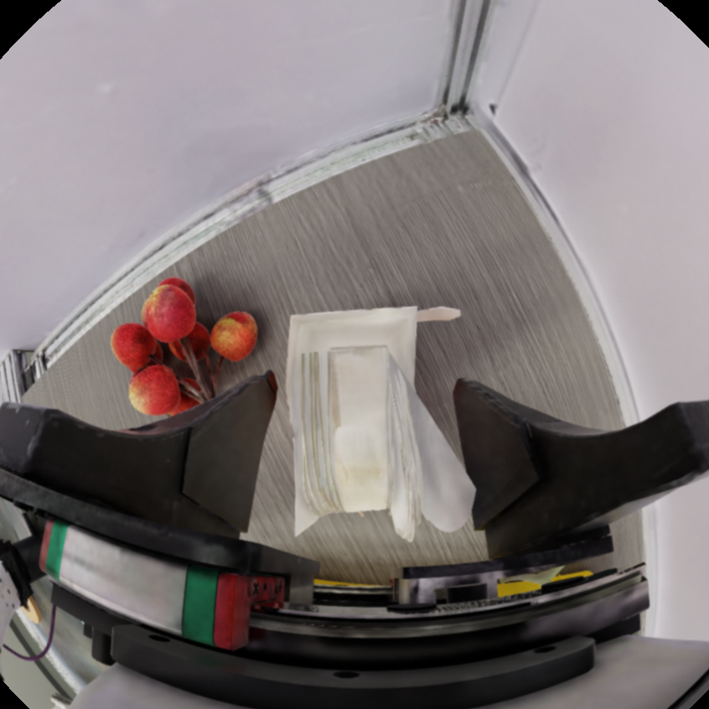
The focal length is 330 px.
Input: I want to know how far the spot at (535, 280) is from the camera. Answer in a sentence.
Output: The photo places the spot at (535, 280) at a depth of 25.7 cm.
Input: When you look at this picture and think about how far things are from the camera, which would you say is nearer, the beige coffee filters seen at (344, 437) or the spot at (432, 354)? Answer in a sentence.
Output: When the beige coffee filters seen at (344, 437) and the spot at (432, 354) are compared by distance to the camera, the closer is the beige coffee filters seen at (344, 437).
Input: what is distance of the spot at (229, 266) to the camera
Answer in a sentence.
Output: The distance from the camera to the spot at (229, 266) comes out to 28.5 cm.
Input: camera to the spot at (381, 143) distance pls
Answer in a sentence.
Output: The spot at (381, 143) lies at roughly 29.6 cm from the camera.
